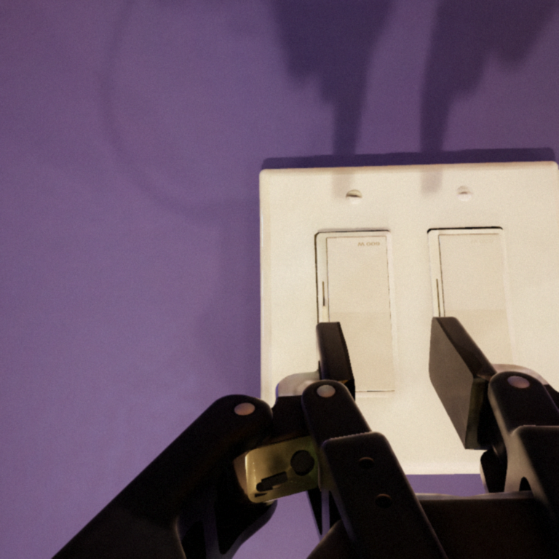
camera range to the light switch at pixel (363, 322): 20.8 cm
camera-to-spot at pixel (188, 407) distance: 21.1 cm
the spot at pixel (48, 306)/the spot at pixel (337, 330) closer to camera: the spot at pixel (337, 330)
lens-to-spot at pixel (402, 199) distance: 22.0 cm
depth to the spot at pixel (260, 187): 22.4 cm
